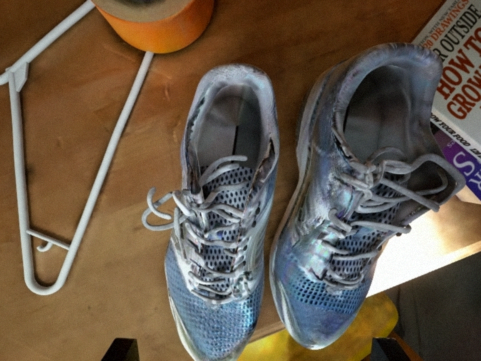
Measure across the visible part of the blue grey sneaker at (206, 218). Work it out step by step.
Real size ≈ 23.7 cm
Endpoints: (191, 355), (224, 63)
Size in the image = sqrt((224 - 191)^2 + (355 - 63)^2) = 294 px
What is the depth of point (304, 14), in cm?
26.5
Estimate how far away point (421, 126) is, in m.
0.167
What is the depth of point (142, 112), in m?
0.260
